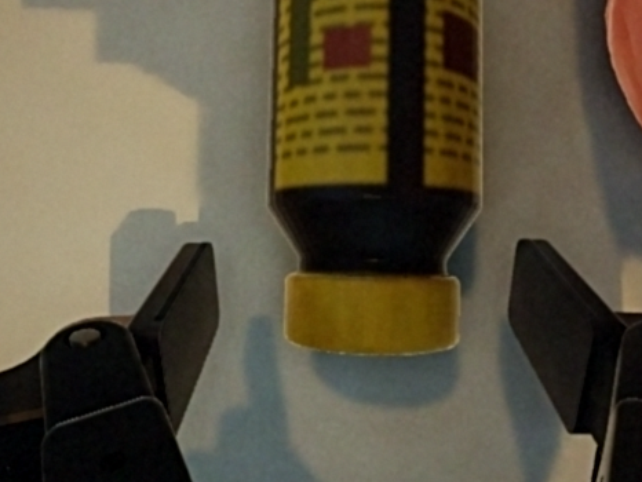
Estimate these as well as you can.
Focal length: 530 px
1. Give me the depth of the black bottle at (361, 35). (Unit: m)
0.105 m
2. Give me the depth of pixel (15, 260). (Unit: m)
0.160 m
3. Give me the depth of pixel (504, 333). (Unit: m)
0.154 m
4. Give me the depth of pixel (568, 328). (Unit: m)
0.089 m
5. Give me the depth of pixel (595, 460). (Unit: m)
0.082 m
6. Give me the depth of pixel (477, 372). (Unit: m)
0.154 m
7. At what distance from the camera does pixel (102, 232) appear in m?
0.159 m
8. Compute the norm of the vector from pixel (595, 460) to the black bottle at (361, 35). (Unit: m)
0.087 m
